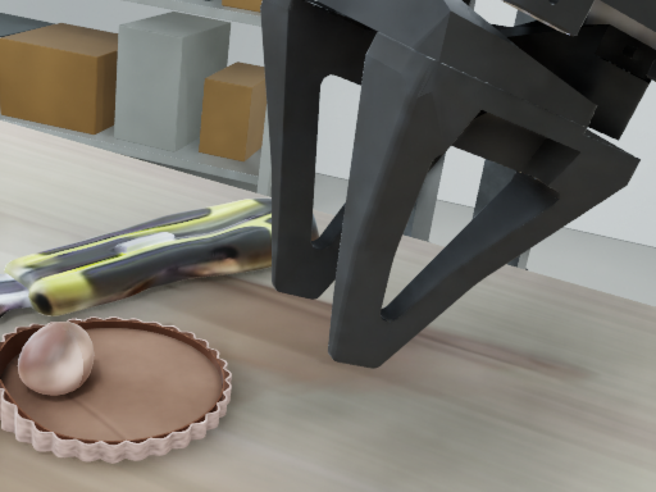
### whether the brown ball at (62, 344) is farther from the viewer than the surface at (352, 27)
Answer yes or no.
Yes.

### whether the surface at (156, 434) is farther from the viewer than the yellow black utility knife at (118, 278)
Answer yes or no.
No.

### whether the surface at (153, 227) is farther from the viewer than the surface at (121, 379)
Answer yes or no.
Yes.

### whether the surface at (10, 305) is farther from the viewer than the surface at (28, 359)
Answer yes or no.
Yes.

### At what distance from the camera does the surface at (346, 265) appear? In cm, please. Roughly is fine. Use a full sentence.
The z-distance from the camera to the surface at (346, 265) is 20 centimetres.

